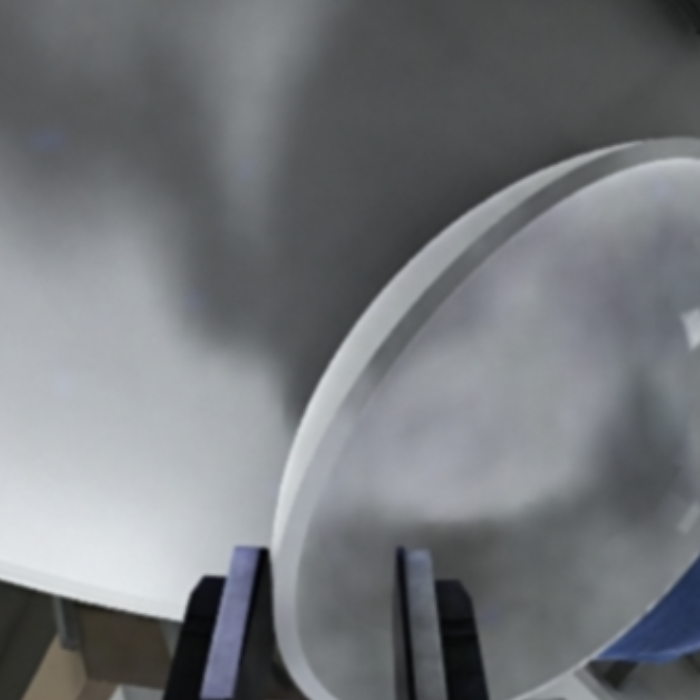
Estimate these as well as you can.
The z-distance from the camera to the surface at (x=133, y=289) is 124 mm.
Of the two, the surface at (x=648, y=625) and the surface at (x=682, y=258), the one nearest the camera is the surface at (x=682, y=258).
The camera depth at the surface at (x=150, y=361) is 132 mm.
Seen from the camera, the surface at (x=119, y=39) lies at a depth of 102 mm.
The camera depth at the surface at (x=182, y=646) is 99 mm.
Measured from the camera, the surface at (x=93, y=241) is 116 mm away.
